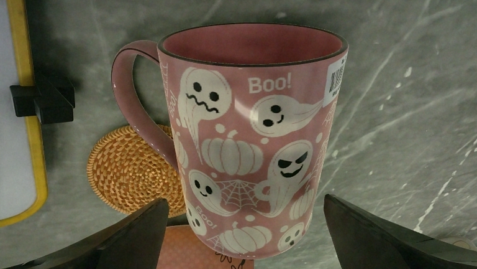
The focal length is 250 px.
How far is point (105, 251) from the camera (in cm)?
8.4
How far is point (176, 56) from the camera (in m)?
0.10
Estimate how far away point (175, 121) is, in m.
0.12
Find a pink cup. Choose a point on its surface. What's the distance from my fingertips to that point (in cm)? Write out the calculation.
Where the fingertips would meet: at (245, 194), depth ≈ 14.0 cm
Pink cup: at (253, 152), depth ≈ 10.4 cm
Forward = object depth − fingertip depth = 10.4 − 14.0 = -3.6 cm
Right of the fingertips ≈ 0.2 cm
Down from the fingertips ≈ -2.5 cm
Distance = √(forward² + right² + down²) = √((-3.6)² + 0.2² + (-2.5)²) = 4.4 cm
